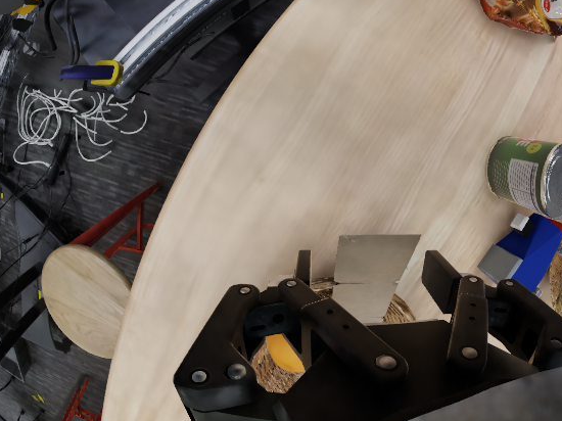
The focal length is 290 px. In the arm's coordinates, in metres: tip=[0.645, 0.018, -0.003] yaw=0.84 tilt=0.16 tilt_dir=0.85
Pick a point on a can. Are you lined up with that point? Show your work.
Can: at (516, 172)
Going straight down, the gripper lands at: (339, 224)
Gap right in the image ≈ 0.145 m
Gap up in the image ≈ 0.056 m
Image right, in the arm's axes = (cos(yaw), sin(yaw)) = (cos(0.84), sin(0.84)) = (0.667, 0.745)
Image up, in the arm's axes = (-sin(yaw), cos(yaw)) = (-0.745, 0.667)
Move = gap right × image right + gap up × image up = 0.145 × (0.667, 0.745) + 0.056 × (-0.745, 0.667) = (0.055, 0.145) m
Goal = tip + move = (0.645, 0.018) + (0.055, 0.145) = (0.700, 0.163) m
Distance to move = √(0.055² + 0.145²) = 0.155 m
Lined up (within 0.02 m)? 0.155 ≥ 0.02, so no
